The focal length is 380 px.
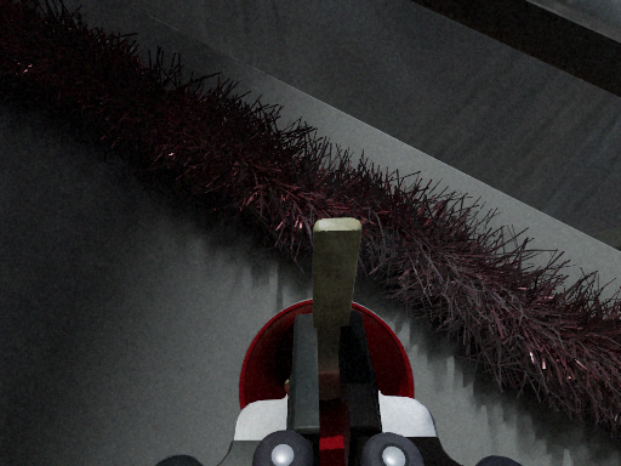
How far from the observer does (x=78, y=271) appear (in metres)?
0.307

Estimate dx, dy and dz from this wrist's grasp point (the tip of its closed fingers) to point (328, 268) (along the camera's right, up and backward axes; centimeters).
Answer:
(-0.2, 2.3, 3.2)

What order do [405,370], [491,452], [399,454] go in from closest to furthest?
1. [399,454]
2. [405,370]
3. [491,452]

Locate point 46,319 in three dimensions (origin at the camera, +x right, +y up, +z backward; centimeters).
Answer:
(-20.6, -6.8, -30.0)

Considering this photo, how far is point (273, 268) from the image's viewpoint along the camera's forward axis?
30.8 centimetres

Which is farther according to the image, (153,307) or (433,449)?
(153,307)

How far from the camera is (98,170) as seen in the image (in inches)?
12.73

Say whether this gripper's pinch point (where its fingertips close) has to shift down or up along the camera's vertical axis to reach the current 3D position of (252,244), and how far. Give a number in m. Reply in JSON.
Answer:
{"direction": "up", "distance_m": 0.022}

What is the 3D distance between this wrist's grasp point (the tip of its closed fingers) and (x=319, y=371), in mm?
23

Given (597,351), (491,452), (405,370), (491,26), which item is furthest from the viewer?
(491,26)

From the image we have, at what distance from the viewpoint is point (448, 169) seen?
12.76 inches

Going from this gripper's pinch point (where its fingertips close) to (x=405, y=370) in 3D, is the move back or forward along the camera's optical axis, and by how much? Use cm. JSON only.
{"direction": "forward", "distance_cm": 7.3}

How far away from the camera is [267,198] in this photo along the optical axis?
0.936 feet

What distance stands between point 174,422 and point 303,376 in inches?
9.55

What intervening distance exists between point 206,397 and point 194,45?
11.77 inches

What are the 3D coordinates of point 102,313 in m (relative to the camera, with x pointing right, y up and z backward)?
(-0.163, -0.063, -0.301)

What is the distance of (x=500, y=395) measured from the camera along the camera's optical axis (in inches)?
11.42

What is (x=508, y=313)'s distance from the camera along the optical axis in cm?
26.2

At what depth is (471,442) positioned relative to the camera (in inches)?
11.17

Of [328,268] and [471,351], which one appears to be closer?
[328,268]

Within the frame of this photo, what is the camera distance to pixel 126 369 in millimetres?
293

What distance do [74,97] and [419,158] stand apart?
0.286m

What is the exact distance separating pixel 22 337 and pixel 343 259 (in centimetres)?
32.3

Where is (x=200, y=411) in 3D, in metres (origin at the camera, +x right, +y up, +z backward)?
(-0.082, -0.134, -0.287)

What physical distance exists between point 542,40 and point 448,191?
14.1 cm

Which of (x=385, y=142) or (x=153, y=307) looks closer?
(x=153, y=307)

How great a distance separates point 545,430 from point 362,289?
0.169 metres
